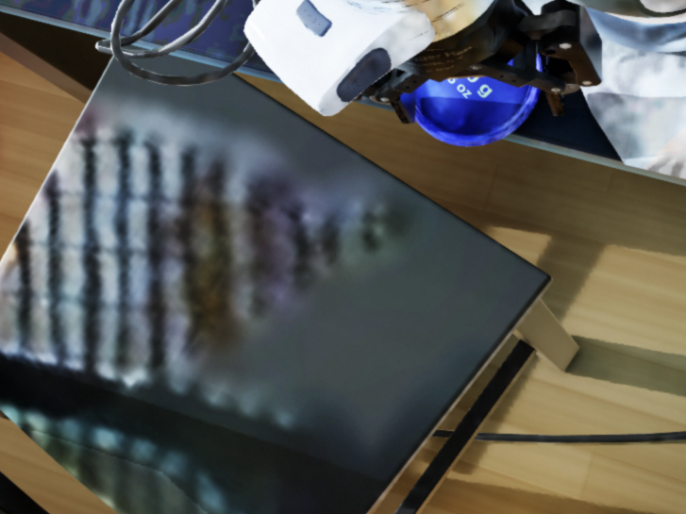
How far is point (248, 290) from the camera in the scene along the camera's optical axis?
1131mm

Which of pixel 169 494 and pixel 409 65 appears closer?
pixel 409 65

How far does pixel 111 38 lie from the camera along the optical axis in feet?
2.22

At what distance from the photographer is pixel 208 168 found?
116.2cm

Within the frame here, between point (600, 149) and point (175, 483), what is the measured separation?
529 millimetres

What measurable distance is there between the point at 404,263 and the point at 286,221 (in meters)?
0.11

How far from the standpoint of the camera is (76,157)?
1200mm

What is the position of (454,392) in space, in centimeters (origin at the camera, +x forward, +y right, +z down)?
(106.8, 9.2, 11.2)

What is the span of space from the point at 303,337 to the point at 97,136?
0.28m

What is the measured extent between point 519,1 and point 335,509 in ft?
1.56

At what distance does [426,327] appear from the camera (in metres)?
1.08

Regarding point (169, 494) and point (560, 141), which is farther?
point (169, 494)

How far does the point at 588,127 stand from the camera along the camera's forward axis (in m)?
0.77

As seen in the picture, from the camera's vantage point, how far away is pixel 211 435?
1117mm

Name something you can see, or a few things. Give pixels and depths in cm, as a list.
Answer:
- chair (254, 334): 112.3 cm

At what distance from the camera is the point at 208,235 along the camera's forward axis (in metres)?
1.15

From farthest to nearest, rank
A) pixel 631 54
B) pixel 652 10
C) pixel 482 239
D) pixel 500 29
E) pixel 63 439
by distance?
pixel 63 439
pixel 482 239
pixel 631 54
pixel 500 29
pixel 652 10

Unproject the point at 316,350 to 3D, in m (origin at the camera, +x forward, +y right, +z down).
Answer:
(1.105, -0.023, 0.080)
